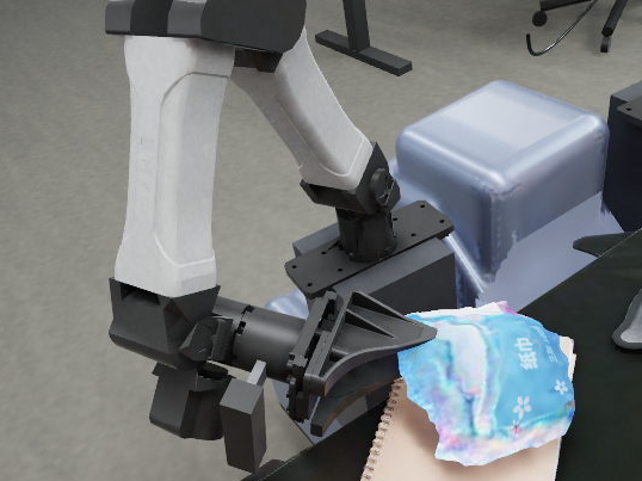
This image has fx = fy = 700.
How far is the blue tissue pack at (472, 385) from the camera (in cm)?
56.1
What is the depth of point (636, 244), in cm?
73.4
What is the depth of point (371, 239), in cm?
78.5
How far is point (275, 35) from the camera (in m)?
0.509
